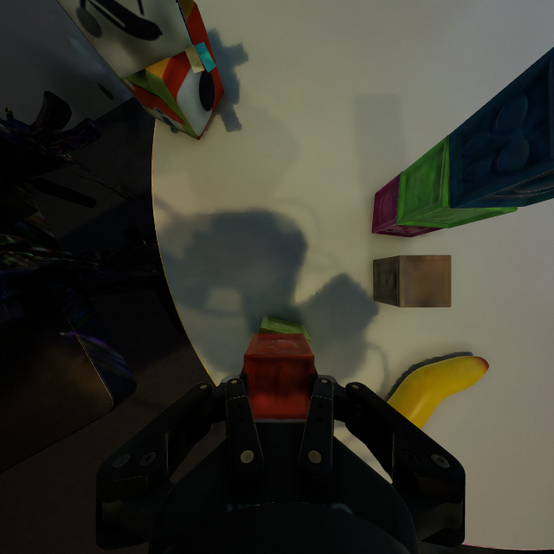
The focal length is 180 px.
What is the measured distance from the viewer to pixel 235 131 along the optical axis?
9.47 inches

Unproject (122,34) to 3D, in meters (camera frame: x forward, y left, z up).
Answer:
(0.141, 0.121, 0.190)

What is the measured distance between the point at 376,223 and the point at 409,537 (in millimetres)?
248

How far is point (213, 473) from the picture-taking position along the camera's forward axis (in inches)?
2.65

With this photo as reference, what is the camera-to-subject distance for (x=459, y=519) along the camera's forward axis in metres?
0.06

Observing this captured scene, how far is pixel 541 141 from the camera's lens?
88 millimetres

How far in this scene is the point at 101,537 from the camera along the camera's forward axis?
6.4 cm

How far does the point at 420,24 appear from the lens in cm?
23.6

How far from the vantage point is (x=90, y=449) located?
1.01 m

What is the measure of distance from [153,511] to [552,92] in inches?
9.27

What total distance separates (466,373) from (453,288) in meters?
0.10

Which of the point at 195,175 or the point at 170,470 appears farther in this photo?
the point at 195,175

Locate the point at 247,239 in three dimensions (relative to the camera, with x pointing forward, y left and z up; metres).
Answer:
(0.242, 0.040, 0.051)

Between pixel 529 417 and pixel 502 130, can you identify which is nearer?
pixel 502 130

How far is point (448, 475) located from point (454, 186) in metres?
0.16

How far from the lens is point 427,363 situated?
0.24m

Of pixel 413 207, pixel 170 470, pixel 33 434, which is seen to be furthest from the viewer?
pixel 33 434
